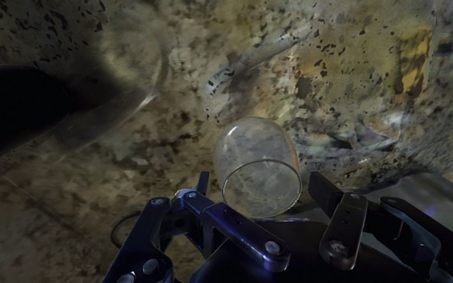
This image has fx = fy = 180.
For the hand to aim right at the spot at pixel 420,177, up or down according to its camera? down
Check whether the clear container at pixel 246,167 sits less than 30 millimeters away from the jaw tips. (yes/no) no
how far in front of the tool tip is the spot at pixel 451,190, along the approach
Use mm. 35 millimeters
Hey, is the spot at pixel 443,199 within 100 millimeters of your fingertips right now? (yes/no) no
how far sideways is the spot at pixel 451,190 from the tool tip
Use mm. 237 millimeters to the right
Is the gripper going to be short of the spot at pixel 420,177 even after moving 28 millimeters in the direction it points? (yes/no) yes
Should the arm shift up or down, in the image from its camera, to be aimed at the spot at pixel 451,190? down
teleop check: sideways distance from claw to the spot at pixel 420,177 in mm? 227 millimeters to the right
